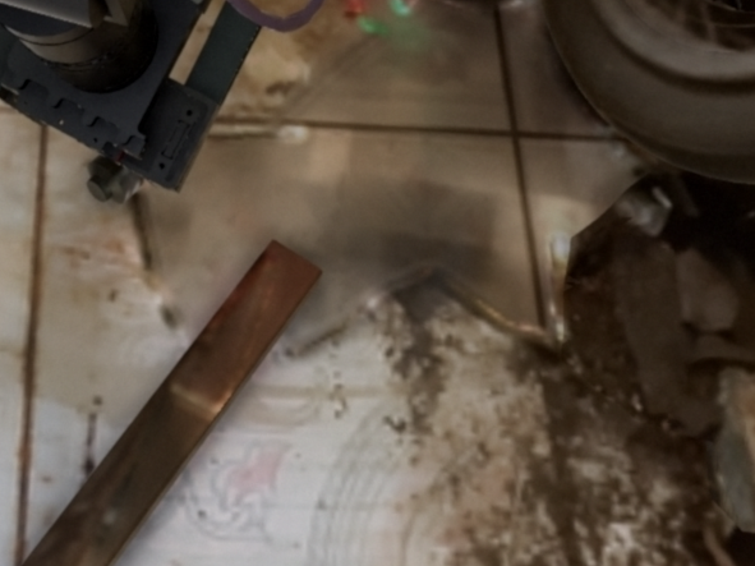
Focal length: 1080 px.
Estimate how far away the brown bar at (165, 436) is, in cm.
58.6
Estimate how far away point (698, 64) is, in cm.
59.8
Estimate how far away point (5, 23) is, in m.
0.431
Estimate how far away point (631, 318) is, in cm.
65.1
